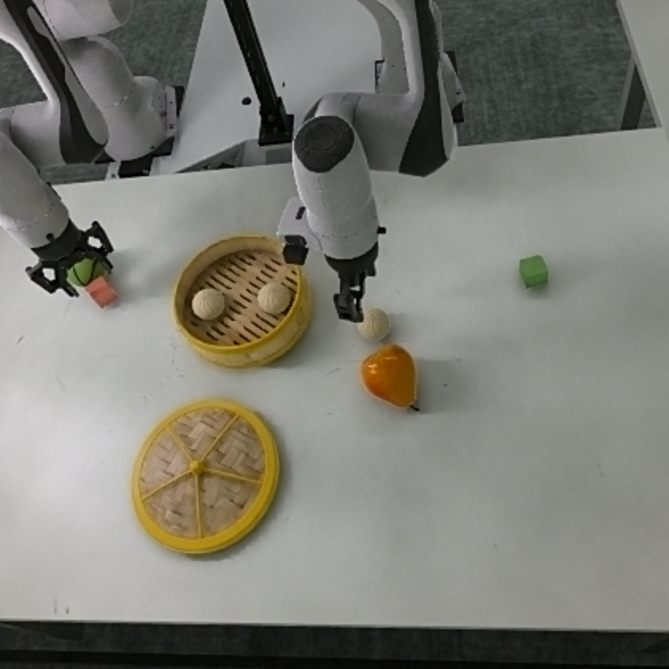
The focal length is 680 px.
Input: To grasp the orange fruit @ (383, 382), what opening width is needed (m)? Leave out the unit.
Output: 0.077
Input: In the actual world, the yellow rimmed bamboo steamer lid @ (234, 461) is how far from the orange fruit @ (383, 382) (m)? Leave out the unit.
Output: 0.243
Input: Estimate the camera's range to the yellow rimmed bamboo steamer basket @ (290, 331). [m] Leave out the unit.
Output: 1.078
